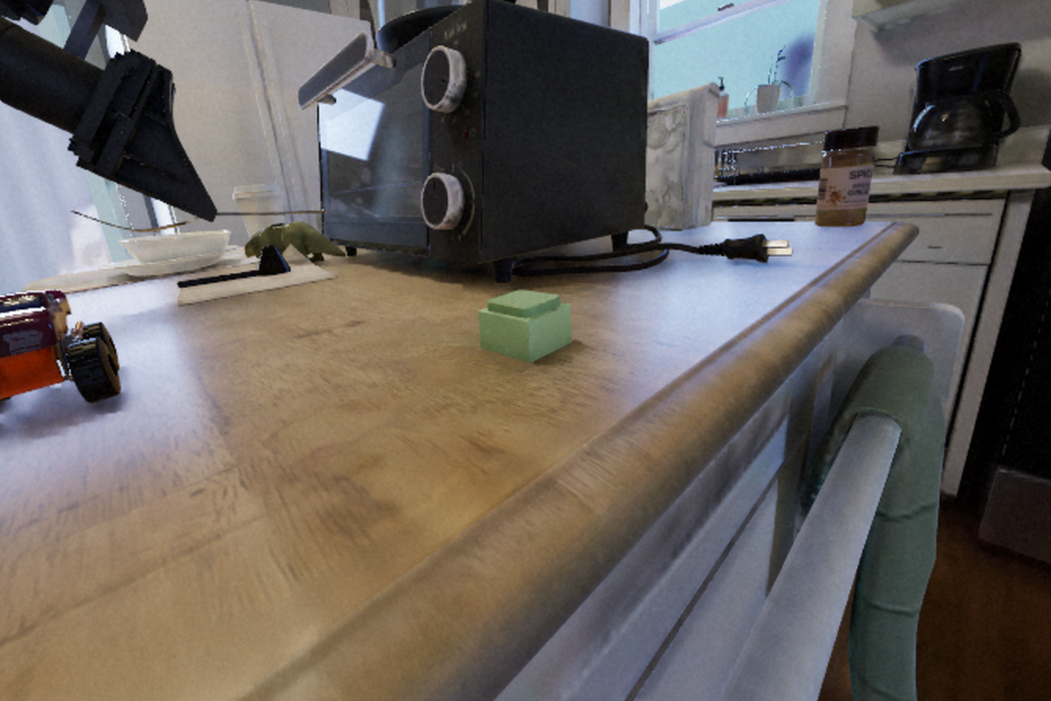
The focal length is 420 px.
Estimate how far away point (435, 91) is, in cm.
31.0
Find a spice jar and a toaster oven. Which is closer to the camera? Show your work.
Spice jar: at (855, 167), depth ≈ 44.8 cm
Toaster oven: at (538, 98), depth ≈ 32.6 cm
Depths: 32.6 < 44.8
Closer to the camera: toaster oven
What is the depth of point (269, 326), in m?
0.283
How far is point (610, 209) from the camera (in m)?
0.404
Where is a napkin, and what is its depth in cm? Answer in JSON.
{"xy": [212, 293], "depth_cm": 40.8}
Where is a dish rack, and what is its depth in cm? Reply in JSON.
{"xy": [756, 159], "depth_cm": 147.5}
